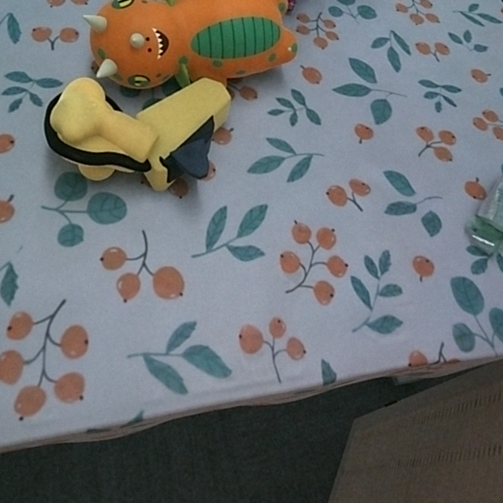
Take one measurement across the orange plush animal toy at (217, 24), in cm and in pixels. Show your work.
True size ≈ 20.6 cm
Edge pixels: (92, 53), (286, 9)
Size in pixels = √((286 - 92)² + (53 - 9)²) = 199 px
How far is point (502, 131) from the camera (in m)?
0.605
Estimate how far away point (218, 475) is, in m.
1.007
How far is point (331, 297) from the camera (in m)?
0.443
